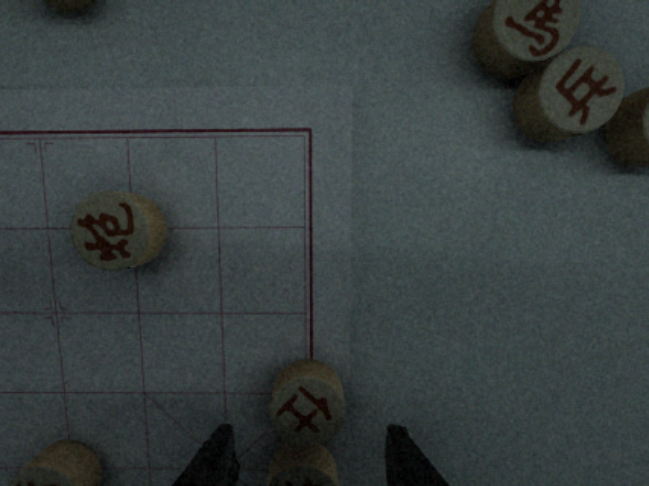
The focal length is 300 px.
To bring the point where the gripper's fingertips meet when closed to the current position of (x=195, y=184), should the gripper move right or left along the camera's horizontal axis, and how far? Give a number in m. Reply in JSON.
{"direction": "left", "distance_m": 0.040}

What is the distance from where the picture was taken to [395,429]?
84mm

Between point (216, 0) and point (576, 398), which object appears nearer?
point (216, 0)

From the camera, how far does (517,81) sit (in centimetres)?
10.5

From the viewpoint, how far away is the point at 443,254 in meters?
0.11

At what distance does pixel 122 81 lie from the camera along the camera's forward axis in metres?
0.10

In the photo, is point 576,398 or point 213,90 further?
point 576,398

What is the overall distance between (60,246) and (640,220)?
0.663 feet

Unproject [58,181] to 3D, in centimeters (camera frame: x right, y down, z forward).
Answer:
(-9.1, -2.1, 9.9)

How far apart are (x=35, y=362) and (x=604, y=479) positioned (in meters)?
0.22

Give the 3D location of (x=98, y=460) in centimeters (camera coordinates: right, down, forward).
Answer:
(-8.5, 8.1, 10.8)

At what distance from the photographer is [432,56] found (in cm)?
10.3

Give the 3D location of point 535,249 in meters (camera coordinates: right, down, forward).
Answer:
(0.074, 0.002, 0.112)

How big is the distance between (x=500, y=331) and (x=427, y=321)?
27mm

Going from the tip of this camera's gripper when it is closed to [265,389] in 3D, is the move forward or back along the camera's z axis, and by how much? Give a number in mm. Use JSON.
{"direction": "forward", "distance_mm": 23}

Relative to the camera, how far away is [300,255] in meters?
0.11

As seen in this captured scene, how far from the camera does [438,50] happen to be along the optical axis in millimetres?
103

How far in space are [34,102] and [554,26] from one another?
0.535ft

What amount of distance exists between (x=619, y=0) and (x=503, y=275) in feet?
0.31

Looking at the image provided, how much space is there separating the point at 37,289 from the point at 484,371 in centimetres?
16.4

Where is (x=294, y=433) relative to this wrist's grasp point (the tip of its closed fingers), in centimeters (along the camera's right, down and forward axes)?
(-0.6, 0.5, 1.1)

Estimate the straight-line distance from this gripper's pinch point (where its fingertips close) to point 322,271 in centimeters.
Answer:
5.1

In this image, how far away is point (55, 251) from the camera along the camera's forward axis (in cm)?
10.1

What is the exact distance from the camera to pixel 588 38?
105 mm
